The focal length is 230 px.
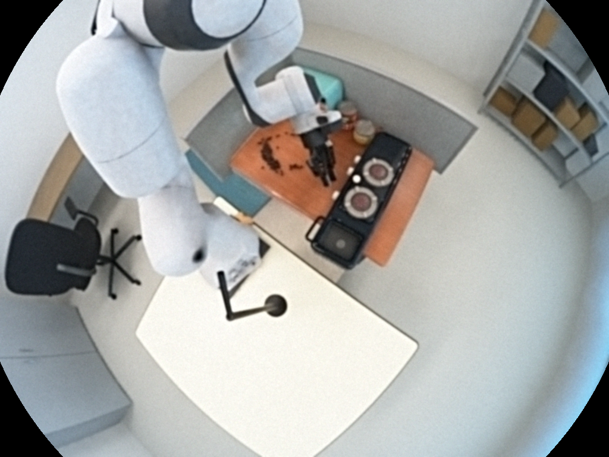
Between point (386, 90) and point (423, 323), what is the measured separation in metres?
1.265

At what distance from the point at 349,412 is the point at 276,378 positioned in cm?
24.2

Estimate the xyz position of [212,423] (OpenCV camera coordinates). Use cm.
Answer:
(-66.1, 139.7, 112.1)

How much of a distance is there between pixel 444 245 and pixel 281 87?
1361 millimetres

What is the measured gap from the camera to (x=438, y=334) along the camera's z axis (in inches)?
45.50

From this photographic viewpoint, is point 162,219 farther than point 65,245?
No

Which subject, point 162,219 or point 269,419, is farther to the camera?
point 269,419

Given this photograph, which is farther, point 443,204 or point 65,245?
point 443,204

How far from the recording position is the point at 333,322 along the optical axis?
1.951 feet

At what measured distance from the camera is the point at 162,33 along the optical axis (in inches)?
3.70

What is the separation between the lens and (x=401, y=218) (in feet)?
2.144

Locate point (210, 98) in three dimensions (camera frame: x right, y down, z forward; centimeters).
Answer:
(-93.8, -129.3, 189.4)

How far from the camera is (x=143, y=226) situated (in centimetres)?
29.5

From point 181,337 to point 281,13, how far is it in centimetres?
84.4

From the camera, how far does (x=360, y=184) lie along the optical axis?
633 mm

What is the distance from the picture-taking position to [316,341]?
23.05 inches

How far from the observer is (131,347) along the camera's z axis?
1.323m
